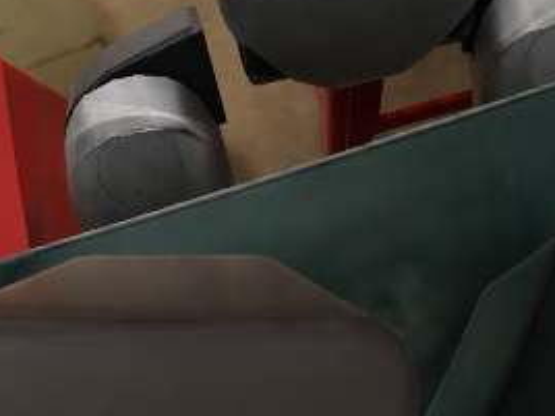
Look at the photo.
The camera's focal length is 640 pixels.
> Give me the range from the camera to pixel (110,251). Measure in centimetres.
Around 22.4 centimetres.
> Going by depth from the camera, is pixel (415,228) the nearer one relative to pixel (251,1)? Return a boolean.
True
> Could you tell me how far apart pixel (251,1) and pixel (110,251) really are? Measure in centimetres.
Around 12.3 centimetres.
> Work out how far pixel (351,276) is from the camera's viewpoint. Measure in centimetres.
Around 21.1 centimetres.
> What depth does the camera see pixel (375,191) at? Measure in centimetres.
Around 21.7 centimetres.
